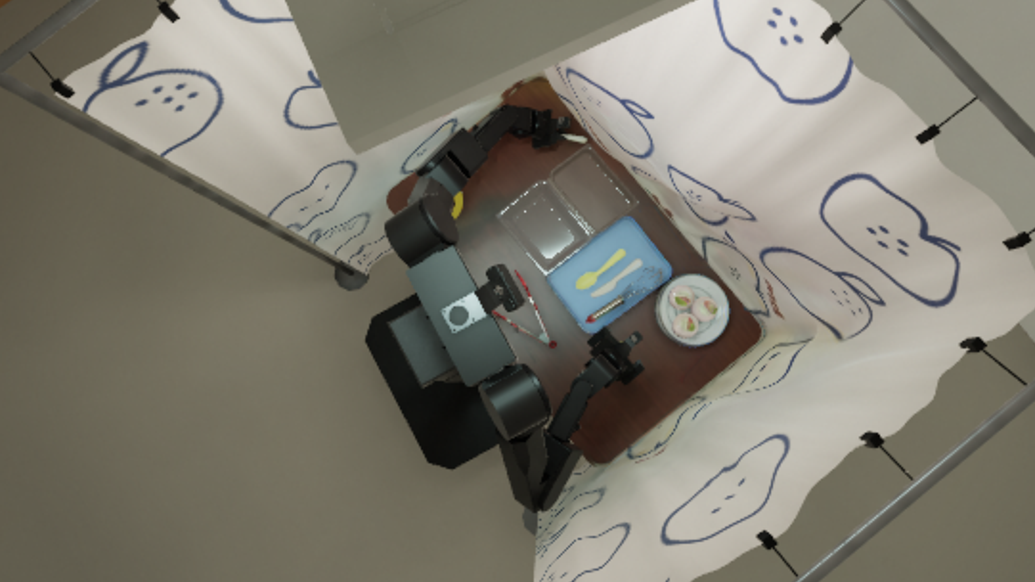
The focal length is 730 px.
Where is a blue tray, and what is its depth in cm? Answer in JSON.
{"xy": [632, 244], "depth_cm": 204.9}
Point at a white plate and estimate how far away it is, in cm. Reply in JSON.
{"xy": [662, 305], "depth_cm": 201.7}
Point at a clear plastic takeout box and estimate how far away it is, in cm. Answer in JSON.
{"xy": [557, 232], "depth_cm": 206.8}
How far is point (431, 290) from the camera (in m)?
1.432
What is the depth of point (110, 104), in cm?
111.8
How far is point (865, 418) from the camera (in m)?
1.010
